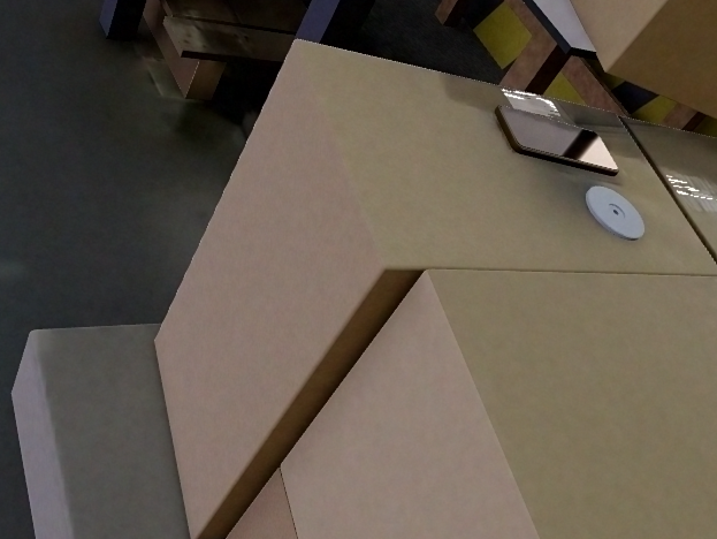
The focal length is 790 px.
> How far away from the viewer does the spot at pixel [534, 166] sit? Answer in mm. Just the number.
852
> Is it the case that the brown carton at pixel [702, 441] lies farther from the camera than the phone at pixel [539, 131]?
no
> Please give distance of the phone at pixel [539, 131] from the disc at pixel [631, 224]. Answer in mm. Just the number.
151
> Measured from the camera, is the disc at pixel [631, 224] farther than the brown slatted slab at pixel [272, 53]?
no
